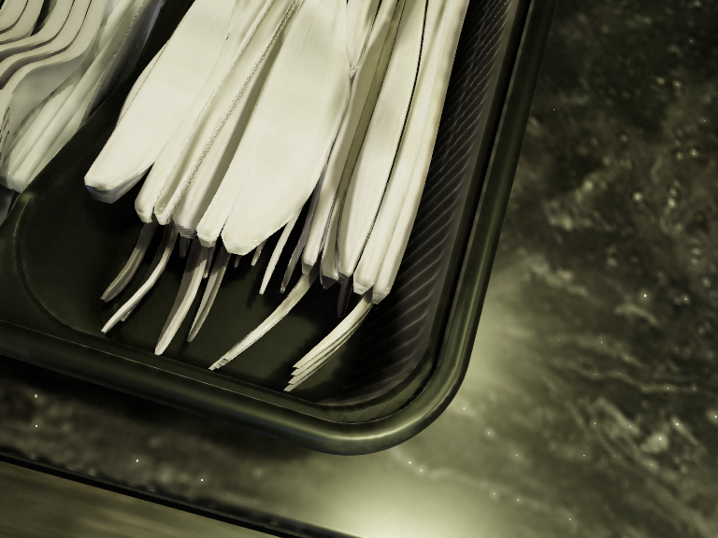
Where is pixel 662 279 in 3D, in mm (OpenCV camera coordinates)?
(96, 3, 247)

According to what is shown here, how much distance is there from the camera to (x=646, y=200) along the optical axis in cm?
25.6

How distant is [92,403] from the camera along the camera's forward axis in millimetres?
214

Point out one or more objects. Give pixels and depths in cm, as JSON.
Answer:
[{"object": "white fork", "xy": [74, 102], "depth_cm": 21.0}, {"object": "white knives", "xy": [189, 286], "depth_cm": 20.2}]

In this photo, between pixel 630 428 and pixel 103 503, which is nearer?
pixel 630 428

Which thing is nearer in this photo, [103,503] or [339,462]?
[339,462]

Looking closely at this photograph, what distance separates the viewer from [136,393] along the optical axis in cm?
14.8

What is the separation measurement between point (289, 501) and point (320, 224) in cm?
8.0

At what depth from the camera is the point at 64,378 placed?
215 millimetres

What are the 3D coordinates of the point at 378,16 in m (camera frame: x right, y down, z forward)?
(0.005, -0.070, 0.215)

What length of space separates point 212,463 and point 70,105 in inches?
4.09

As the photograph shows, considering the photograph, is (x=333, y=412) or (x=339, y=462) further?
(x=339, y=462)

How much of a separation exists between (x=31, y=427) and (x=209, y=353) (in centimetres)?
5.1

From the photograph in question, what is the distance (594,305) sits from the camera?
0.791 ft

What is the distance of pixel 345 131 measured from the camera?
7.66 inches

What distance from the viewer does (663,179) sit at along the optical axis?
0.850ft

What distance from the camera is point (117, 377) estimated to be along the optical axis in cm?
14.6

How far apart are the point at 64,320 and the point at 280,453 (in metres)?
0.08
